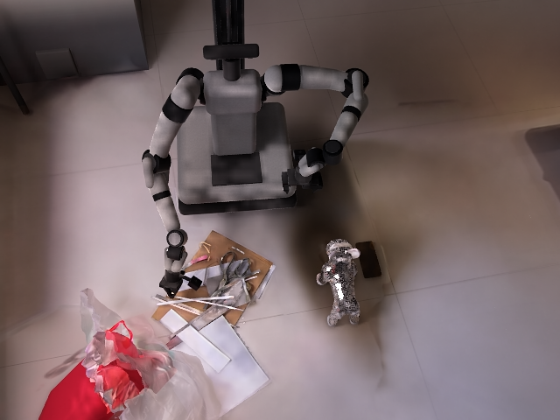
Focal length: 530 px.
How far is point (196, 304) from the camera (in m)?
2.05
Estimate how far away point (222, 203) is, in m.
2.17
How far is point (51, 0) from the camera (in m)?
2.22
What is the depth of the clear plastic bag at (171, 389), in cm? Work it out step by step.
Physical size ≈ 50.0 cm
Endpoints: (82, 360), (221, 406)
Size in pixels = √((221 - 82)² + (406 - 360)²) = 146 px
Depth = focal length · physical size / size in pixels = 530 · 50.0 / 146 = 181.5 cm
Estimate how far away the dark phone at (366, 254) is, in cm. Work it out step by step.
Physical size ≈ 15.9 cm
Endpoints: (363, 241), (373, 277)
Size in pixels = √((373 - 363)² + (277 - 241)²) = 37 px
Depth = focal length · physical size / size in pixels = 530 · 15.9 / 37 = 227.8 cm
